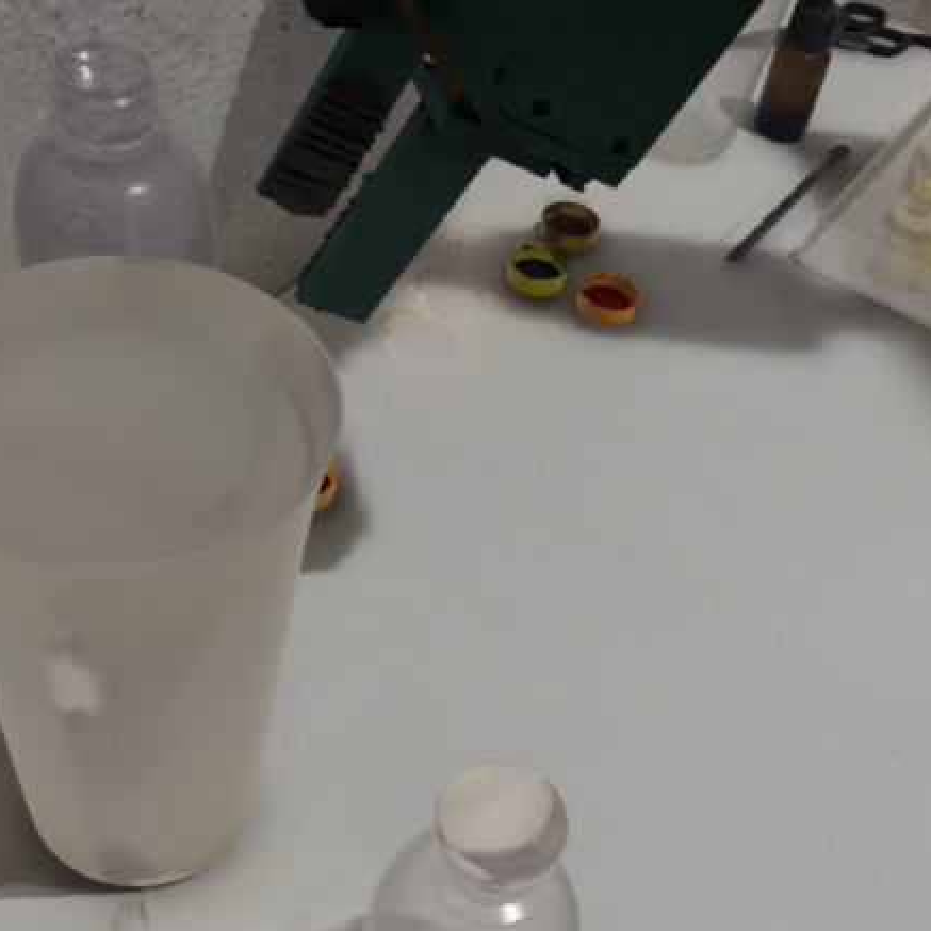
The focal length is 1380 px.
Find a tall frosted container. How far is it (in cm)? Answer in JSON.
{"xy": [69, 508], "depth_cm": 30.2}
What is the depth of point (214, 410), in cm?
32.8
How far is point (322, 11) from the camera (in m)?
0.363
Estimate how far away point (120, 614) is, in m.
0.288
